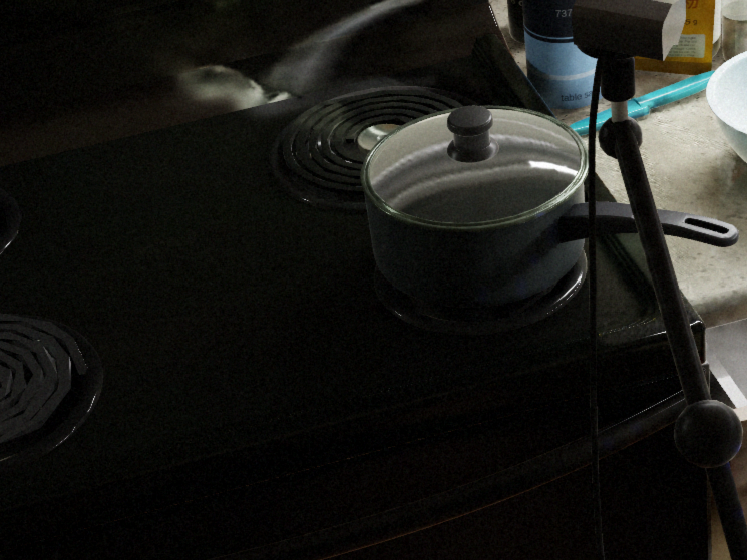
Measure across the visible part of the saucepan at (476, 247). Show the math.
Actual span: about 17.7 cm
Edge pixels: (373, 252), (584, 243)
Span in the image = sqrt((584 - 373)^2 + (252 - 243)^2) = 211 px
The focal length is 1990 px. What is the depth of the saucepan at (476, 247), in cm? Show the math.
Distance from the camera = focal length * actual span / span in the image = 1990 * 17.7 / 211 = 166.9 cm
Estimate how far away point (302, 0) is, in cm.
198.6
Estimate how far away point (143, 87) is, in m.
1.985
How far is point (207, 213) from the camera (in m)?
1.829
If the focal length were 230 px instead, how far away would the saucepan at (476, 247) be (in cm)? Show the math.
Distance from the camera = focal length * actual span / span in the image = 230 * 17.7 / 211 = 19.3 cm
